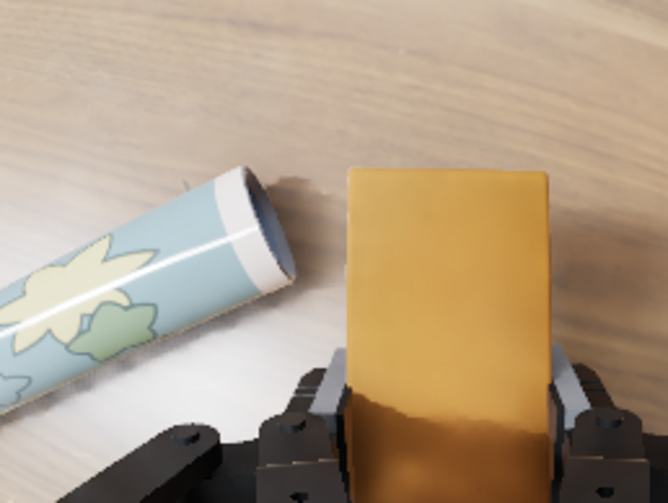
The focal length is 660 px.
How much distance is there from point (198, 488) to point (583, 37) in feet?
0.686

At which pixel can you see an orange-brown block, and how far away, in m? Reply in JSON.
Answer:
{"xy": [485, 382], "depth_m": 0.126}

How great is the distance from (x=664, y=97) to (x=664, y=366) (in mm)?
101

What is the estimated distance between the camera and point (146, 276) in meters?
0.204

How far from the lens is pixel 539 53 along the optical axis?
9.10 inches

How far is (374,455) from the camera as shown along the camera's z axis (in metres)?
0.128

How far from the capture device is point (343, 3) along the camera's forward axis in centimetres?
24.6

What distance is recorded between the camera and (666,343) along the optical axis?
211 mm

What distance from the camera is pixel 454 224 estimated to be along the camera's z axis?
0.428 feet

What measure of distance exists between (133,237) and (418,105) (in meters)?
0.111

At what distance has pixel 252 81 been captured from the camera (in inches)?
9.76

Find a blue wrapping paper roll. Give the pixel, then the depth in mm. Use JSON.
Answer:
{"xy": [73, 333], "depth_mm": 208}

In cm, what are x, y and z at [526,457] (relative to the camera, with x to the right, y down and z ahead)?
(3.8, 4.1, 12.3)

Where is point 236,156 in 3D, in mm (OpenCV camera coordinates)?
(-37, -35, 245)

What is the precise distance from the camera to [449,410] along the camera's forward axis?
127mm
